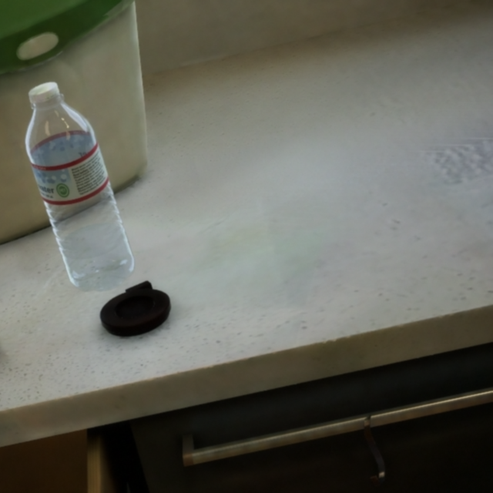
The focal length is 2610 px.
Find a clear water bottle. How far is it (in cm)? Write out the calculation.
Position in the image: (82, 215)
Endpoints: (46, 101), (109, 290)
Size in the image = √((109 - 46)² + (290 - 101)²) = 199 px
Real size ≈ 18.8 cm
Distance = focal length × real size / size in the image = 2610 × 18.8 / 199 = 246.6 cm
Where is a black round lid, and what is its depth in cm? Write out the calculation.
Position in the image: (134, 306)
Endpoints: (106, 331), (165, 293)
Size in the image = √((165 - 106)² + (331 - 293)²) = 70 px
Real size ≈ 6.4 cm
Distance = focal length × real size / size in the image = 2610 × 6.4 / 70 = 238.6 cm
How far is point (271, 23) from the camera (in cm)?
274.5
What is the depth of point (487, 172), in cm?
239.3
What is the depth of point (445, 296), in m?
2.22
